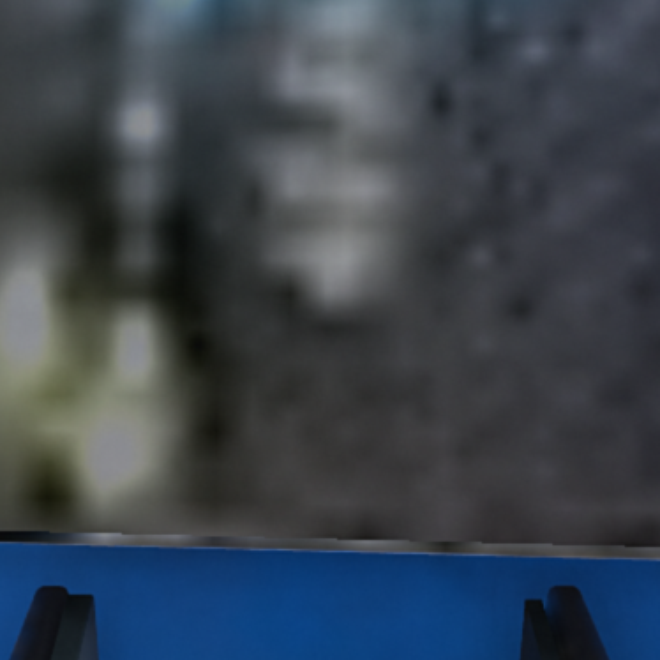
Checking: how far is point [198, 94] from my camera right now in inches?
5.2 in or so.
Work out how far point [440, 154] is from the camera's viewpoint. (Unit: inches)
Somewhere near 5.1 in.
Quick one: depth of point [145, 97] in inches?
The camera is 5.3 in from point [145, 97].
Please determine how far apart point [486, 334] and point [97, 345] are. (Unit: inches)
1.7 in
